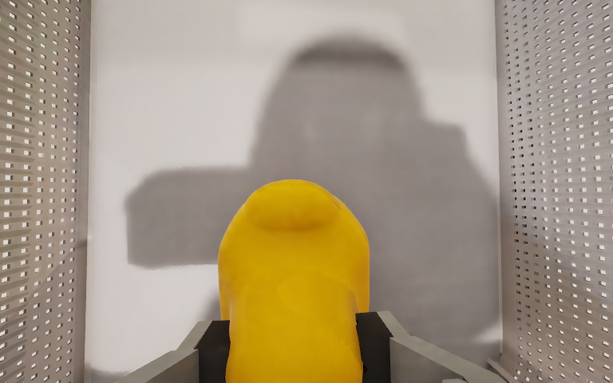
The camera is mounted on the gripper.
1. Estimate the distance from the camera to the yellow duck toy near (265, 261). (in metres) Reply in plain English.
The depth is 0.079 m.
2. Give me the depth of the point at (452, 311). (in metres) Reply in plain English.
0.146 m.
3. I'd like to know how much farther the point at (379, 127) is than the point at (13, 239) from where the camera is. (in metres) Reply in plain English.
The gap is 0.050 m.
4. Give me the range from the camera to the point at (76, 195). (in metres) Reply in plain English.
Looks like 0.122 m.
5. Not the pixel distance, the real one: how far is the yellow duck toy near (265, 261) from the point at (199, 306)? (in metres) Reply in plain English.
0.083 m or so.
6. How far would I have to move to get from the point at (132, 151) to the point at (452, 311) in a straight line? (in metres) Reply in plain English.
Around 0.221 m, point to point.
